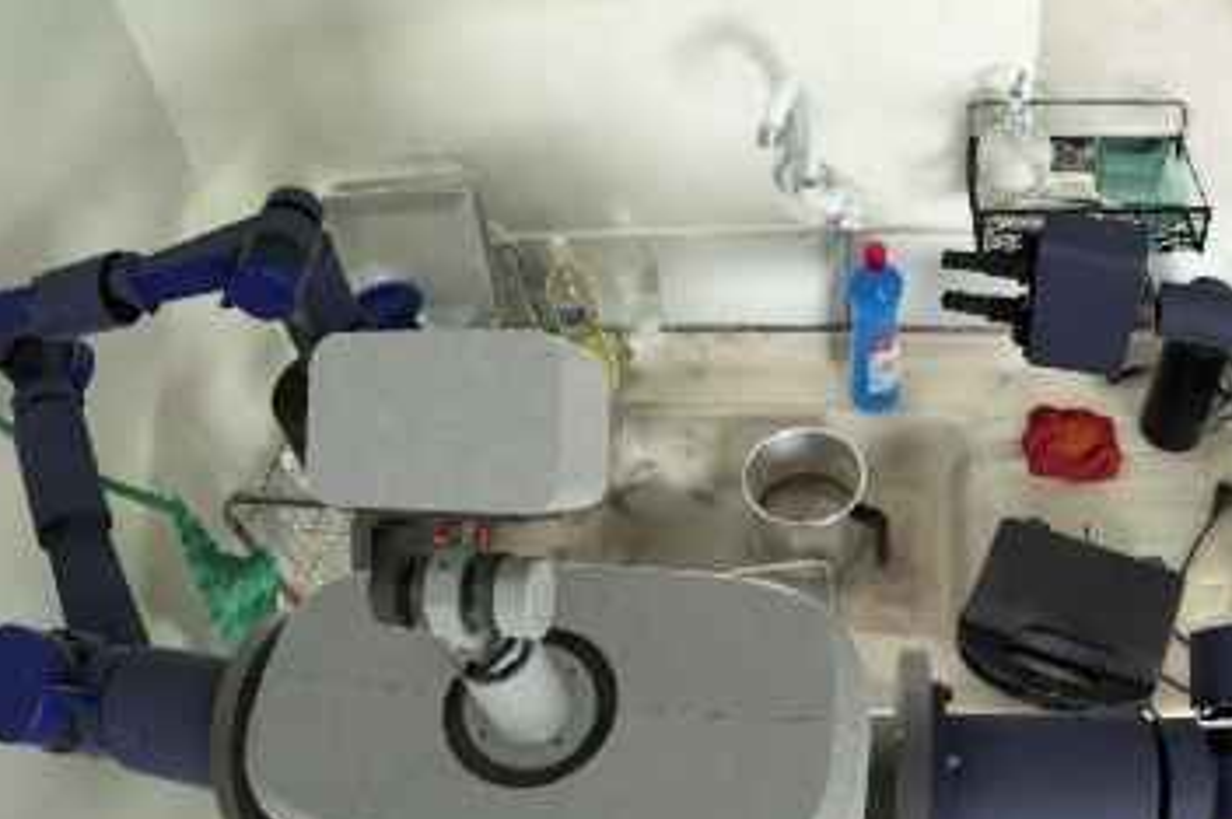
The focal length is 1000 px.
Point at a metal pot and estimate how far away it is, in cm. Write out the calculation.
Position in the image: (824, 484)
Edge pixels: (753, 518), (864, 490)
Apparent size = sqrt((864 - 753)**2 + (518 - 490)**2) = 114 px
Real size ~ 13.7 cm
Distance from the camera = focal length * real size / apparent size = 1000 * 13.7 / 114 = 120.2 cm
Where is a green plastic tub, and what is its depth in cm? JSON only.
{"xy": [1163, 176], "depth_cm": 105.4}
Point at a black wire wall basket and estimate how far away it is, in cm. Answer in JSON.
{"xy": [1184, 236], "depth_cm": 99.1}
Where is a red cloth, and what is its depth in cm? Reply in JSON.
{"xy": [1086, 453], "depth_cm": 118.6}
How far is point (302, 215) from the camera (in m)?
0.696
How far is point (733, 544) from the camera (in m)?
1.300
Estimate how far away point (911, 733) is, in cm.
46.2
